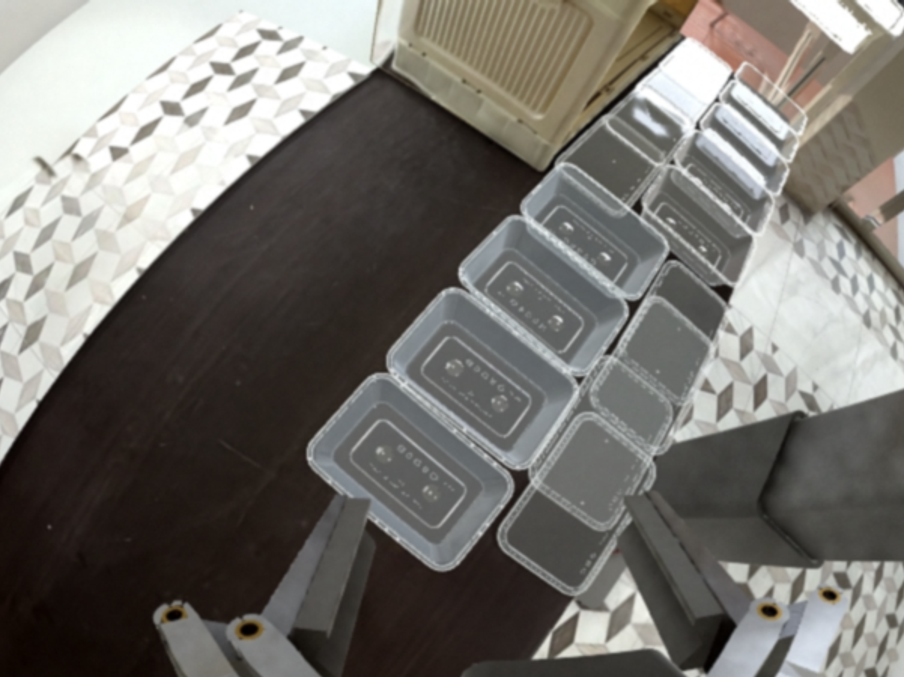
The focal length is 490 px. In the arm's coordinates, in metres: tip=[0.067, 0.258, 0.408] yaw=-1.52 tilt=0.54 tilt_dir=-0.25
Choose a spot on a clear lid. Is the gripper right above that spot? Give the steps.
Clear lid: pixel (609, 467)
Spot straight below the gripper: (418, 500)
Error right in the picture ≈ 0.203 m
Error up in the picture ≈ 0.032 m
Picture right, in the arm's axes = (cos(yaw), sin(yaw)) = (cos(-1.52), sin(-1.52)) = (0.051, -0.999)
Picture up, in the arm's axes = (-sin(yaw), cos(yaw)) = (0.999, 0.051)
Move = error right * picture right + error up * picture up = 0.203 * (0.051, -0.999) + 0.032 * (0.999, 0.051) = (0.042, -0.201) m
New position = tip + move = (0.067, 0.258) + (0.042, -0.201) = (0.109, 0.057) m
Length of the move = sqrt(0.042^2 + (-0.201)^2) = 0.205 m
Lined up (within 0.02 m)? 0.205 >= 0.02, so no
